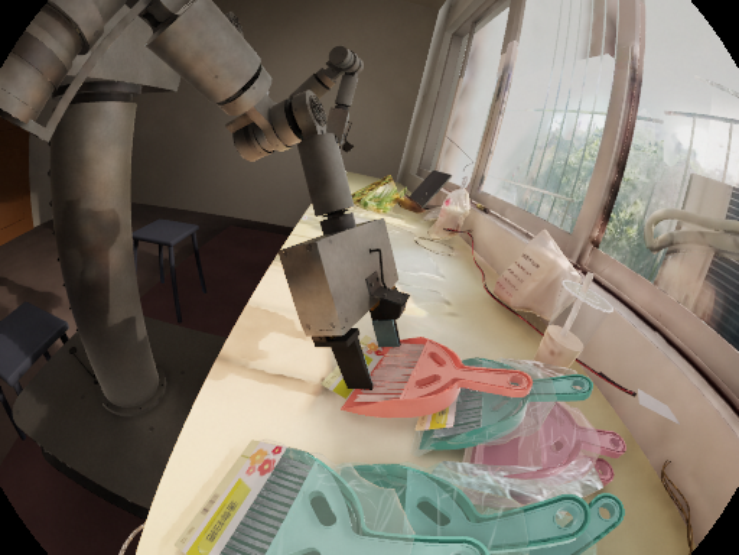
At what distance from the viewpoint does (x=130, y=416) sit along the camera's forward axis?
43.8cm

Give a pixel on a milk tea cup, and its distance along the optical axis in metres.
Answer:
[575, 328], 0.324 metres

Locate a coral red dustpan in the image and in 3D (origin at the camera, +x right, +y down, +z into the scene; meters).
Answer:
(436, 402), at (0.066, 0.122, 0.263)

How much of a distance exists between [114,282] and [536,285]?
0.801m

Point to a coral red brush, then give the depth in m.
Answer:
(387, 373), 0.317 m

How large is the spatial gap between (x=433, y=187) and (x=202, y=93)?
1.209 m

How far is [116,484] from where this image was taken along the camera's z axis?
295 mm

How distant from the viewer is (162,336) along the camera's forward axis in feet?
2.261

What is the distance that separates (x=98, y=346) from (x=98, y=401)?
0.211 m

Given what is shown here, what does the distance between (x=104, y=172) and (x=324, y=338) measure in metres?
0.409

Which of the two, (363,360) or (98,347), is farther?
(98,347)

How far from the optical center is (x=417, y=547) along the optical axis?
0.120 metres

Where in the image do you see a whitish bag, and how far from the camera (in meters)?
(526, 286), 0.559 meters

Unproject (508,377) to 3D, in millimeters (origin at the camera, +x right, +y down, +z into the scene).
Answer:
(147, 106, 273)

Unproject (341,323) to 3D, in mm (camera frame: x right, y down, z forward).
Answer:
(-24, 38, 243)

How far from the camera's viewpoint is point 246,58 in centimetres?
17.9

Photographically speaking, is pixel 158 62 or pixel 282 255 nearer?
pixel 282 255

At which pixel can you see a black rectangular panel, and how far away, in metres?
(438, 178), 1.307 metres

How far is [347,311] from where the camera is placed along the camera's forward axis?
0.254 m

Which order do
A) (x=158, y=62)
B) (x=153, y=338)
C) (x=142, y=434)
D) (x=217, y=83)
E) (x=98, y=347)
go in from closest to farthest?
(x=217, y=83)
(x=158, y=62)
(x=98, y=347)
(x=142, y=434)
(x=153, y=338)

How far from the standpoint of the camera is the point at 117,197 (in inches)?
12.88

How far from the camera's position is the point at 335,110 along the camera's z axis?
1.961 feet
